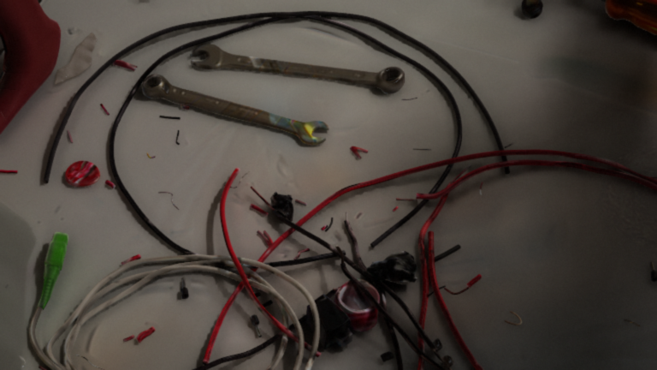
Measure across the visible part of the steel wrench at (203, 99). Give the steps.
Physical size: about 11.8 cm
Endpoints: (142, 82), (313, 132)
Size in the image = sqrt((313 - 142)^2 + (132 - 82)^2) = 178 px
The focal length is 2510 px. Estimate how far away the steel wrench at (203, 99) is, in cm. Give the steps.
Distance from the camera = focal length * physical size / size in the image = 2510 * 11.8 / 178 = 166.4 cm
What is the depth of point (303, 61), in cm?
163.3
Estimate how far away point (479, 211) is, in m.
1.53
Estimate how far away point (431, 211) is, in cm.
153.5
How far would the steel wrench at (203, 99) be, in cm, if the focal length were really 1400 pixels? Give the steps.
Distance from the camera = focal length * physical size / size in the image = 1400 * 11.8 / 178 = 92.8 cm
